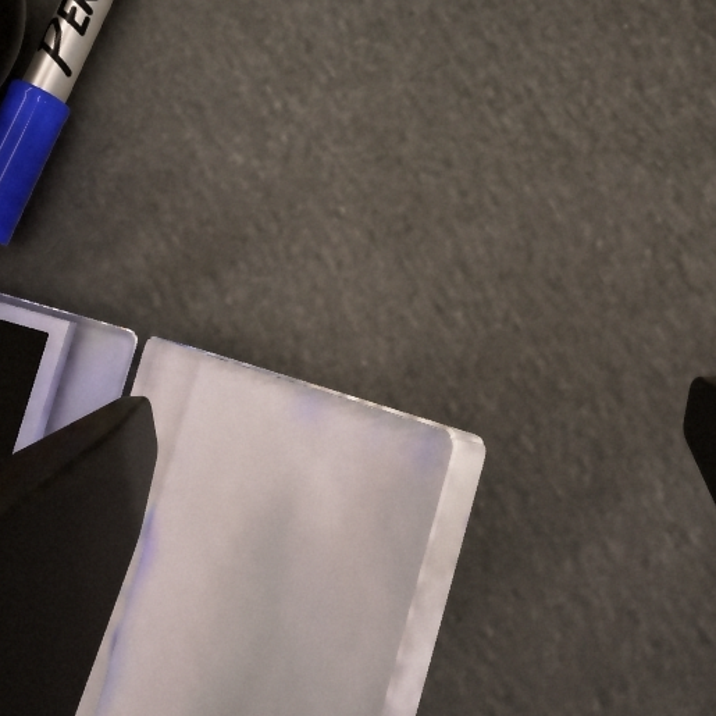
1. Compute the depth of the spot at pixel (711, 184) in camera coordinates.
0.204 m.
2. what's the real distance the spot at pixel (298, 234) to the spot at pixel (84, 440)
0.126 m.
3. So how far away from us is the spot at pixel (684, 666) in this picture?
0.202 m.
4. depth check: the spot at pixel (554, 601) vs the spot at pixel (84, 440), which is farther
The spot at pixel (554, 601).
